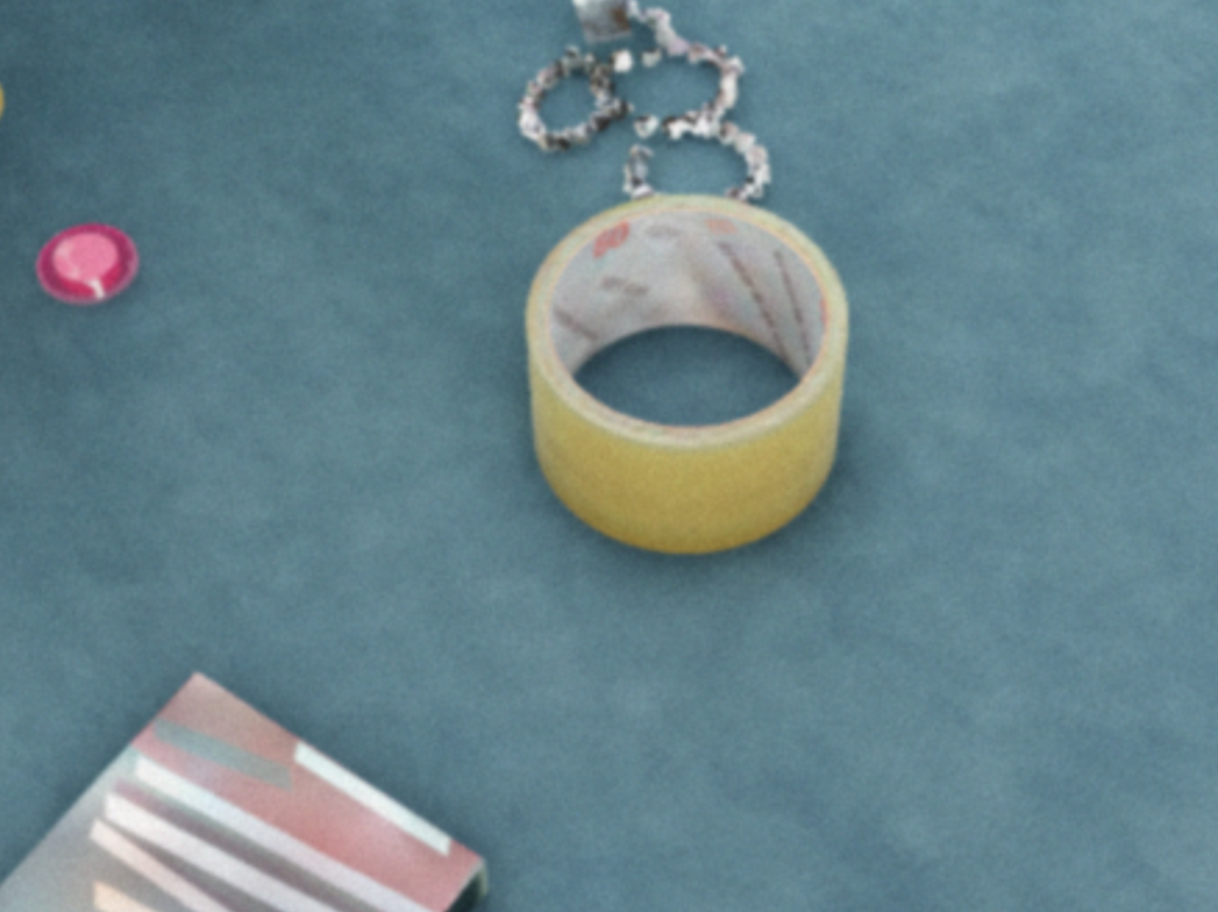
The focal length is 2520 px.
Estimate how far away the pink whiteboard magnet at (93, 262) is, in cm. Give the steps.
True span ≈ 3.0 cm
Edges: (40, 280), (135, 249)
Span in pixels = √((135 − 40)² + (280 − 249)²) = 100 px
Distance = focal length × true span ÷ span in pixels = 2520 × 3.0 ÷ 100 = 75.6 cm
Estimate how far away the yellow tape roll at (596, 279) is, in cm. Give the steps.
True span ≈ 10.3 cm
Edges: (686, 195), (686, 552)
Span in pixels = 552 − 195 = 357 px
Distance = focal length × true span ÷ span in pixels = 2520 × 10.3 ÷ 357 = 72.7 cm
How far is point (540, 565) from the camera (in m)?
0.715
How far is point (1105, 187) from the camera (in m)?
0.799
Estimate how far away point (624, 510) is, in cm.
70.6
